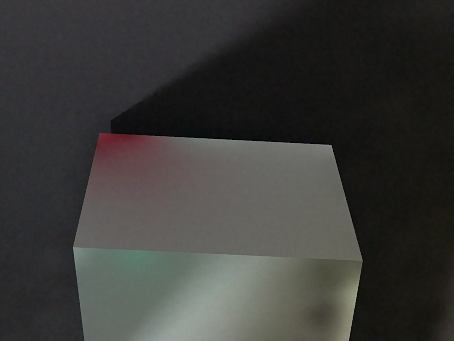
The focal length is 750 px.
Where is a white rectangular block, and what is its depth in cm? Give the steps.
Pixel: (228, 328)
Opposite edges: (76, 272), (361, 272)
Apparent size = 361 − 76 = 285 px
Real size ≈ 3.0 cm
Distance = focal length × real size ÷ apparent size = 750 × 3.0 ÷ 285 = 7.9 cm
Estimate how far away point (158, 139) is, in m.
0.097
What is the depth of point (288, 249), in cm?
8.0
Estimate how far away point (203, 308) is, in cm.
8.2
